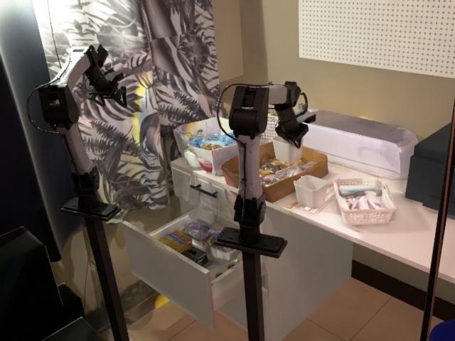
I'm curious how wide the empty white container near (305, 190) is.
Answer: 0.3 ft
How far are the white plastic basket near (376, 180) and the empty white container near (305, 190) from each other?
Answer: 0.9 ft
